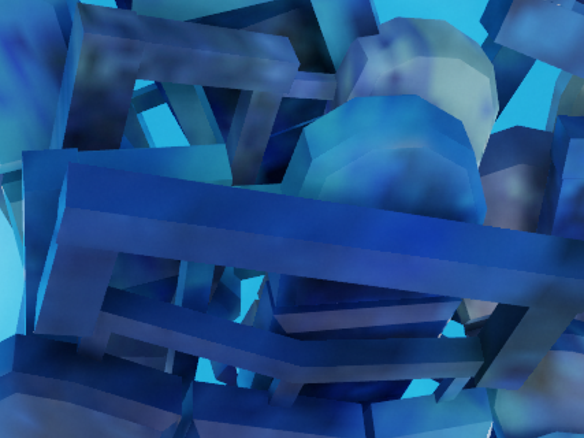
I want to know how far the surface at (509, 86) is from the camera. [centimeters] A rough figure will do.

around 8 cm

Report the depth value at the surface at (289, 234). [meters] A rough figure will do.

around 0.06 m

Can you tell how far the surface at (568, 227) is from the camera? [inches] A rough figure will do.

around 3 in

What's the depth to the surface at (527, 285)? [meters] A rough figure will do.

around 0.06 m

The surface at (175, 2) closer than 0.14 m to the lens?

yes

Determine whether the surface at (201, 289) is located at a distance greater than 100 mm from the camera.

no

